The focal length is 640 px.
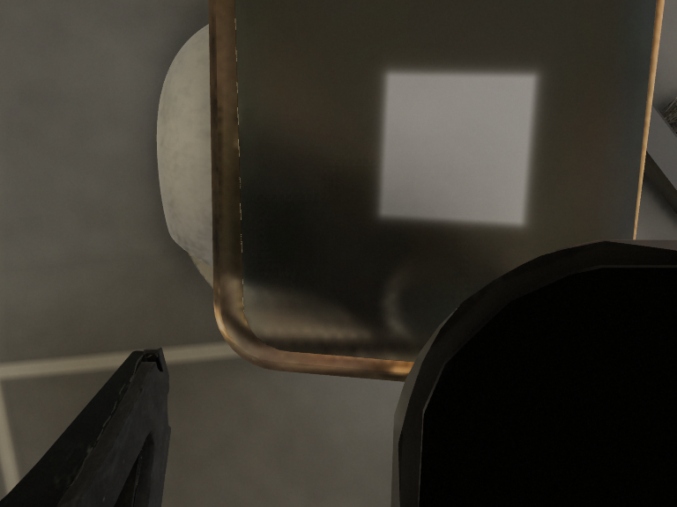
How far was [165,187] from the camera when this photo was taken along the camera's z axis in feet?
0.484

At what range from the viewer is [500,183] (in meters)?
0.103

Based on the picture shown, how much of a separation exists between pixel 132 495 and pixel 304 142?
0.217ft

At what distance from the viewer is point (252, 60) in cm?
9.9

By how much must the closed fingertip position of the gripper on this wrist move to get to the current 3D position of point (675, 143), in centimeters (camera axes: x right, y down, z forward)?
(7.9, -5.2, 5.4)

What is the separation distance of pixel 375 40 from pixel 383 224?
2.9 centimetres

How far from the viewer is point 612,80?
0.101 meters

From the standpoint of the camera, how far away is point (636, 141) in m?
0.103

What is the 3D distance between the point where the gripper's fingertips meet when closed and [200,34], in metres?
0.090

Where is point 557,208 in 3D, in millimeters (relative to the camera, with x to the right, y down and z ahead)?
(36, -7, 104)

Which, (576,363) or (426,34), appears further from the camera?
(426,34)

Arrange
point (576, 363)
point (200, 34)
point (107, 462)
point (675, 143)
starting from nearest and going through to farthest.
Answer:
point (576, 363)
point (107, 462)
point (200, 34)
point (675, 143)

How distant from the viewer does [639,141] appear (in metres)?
0.103

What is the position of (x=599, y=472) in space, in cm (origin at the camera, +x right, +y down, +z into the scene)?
(0.8, 0.7, 2.0)

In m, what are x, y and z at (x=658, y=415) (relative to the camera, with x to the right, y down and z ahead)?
(0.009, 0.005, 0.019)

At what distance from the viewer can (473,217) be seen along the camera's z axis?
104mm

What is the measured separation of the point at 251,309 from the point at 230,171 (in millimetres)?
23

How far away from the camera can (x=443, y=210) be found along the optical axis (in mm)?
104

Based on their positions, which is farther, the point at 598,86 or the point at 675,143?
the point at 675,143

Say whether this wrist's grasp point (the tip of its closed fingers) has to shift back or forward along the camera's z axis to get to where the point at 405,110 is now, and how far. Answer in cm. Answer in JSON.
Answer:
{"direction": "back", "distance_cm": 1.9}

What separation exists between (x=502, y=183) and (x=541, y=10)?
0.027 metres

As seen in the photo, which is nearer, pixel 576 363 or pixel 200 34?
pixel 576 363

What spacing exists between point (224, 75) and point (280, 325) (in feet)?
0.135

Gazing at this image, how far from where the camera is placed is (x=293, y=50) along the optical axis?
0.099 m

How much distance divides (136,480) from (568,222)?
0.085m

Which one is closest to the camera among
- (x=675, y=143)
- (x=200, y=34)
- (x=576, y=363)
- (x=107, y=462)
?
(x=576, y=363)

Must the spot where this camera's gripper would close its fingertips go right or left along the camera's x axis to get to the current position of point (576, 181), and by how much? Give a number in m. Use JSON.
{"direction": "right", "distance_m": 0.026}
